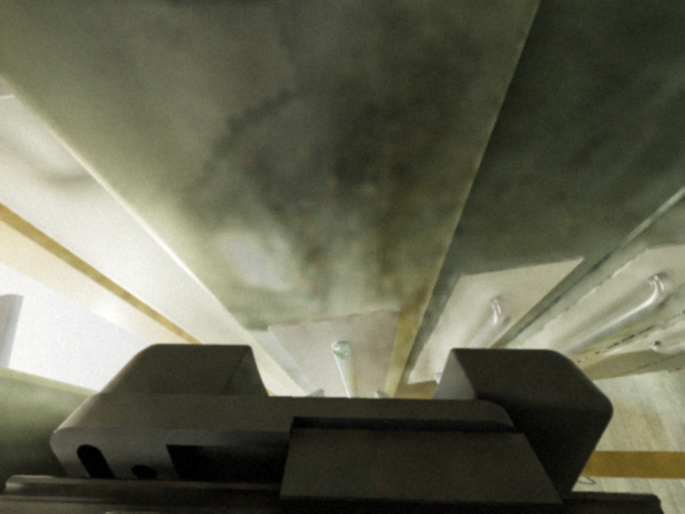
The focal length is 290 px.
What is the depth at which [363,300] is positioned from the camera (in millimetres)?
111

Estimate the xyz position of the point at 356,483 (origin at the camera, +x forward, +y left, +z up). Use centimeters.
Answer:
(3.1, -0.2, -2.4)

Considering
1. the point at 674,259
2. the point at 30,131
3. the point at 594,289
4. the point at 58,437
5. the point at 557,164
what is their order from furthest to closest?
the point at 594,289 > the point at 674,259 > the point at 557,164 > the point at 30,131 > the point at 58,437

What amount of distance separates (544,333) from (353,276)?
193 mm

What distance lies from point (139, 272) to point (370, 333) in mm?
98

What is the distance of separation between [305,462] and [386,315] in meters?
0.091

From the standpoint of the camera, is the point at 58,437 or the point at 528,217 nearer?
the point at 58,437

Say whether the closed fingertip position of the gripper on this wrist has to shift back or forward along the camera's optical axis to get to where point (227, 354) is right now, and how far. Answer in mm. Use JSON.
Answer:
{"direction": "back", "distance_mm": 102}

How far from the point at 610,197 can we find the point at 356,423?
0.380ft

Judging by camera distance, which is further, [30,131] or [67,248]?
[67,248]

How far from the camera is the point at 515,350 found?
48 mm

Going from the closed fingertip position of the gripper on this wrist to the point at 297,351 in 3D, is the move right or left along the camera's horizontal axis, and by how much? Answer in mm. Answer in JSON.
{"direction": "left", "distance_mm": 27}

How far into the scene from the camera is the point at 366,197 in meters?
0.068

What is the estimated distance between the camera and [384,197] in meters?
0.069

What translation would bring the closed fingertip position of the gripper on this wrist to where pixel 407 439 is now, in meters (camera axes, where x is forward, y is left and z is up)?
(-0.115, -0.004, 0.051)

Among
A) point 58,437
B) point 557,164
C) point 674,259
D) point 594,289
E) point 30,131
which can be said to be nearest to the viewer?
point 58,437

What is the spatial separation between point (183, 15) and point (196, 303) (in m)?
0.113

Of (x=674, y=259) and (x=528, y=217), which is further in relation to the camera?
(x=674, y=259)

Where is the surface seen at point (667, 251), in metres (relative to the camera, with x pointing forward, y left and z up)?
(0.129, -0.147, 0.003)

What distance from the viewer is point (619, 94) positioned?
6.7 cm

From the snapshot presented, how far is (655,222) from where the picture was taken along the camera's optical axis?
0.369 ft

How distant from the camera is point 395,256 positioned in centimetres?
8.9

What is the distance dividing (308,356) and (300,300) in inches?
2.35

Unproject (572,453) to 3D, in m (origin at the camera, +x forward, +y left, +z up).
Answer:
(0.044, -0.036, -0.030)

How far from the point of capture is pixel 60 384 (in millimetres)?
67

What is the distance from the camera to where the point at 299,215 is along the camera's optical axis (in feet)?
0.230

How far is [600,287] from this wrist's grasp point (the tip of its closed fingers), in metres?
0.147
